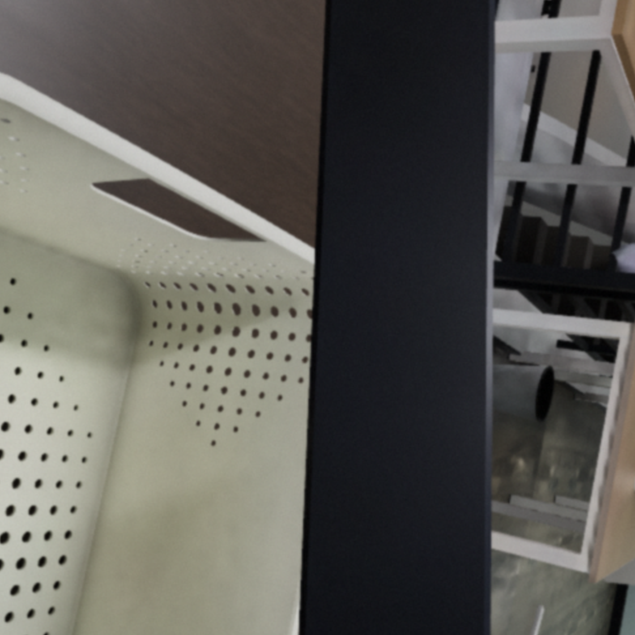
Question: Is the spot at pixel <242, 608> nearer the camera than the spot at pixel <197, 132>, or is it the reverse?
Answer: spot at pixel <242, 608>

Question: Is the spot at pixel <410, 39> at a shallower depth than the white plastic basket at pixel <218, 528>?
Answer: yes

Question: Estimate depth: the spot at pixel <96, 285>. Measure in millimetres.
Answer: 441

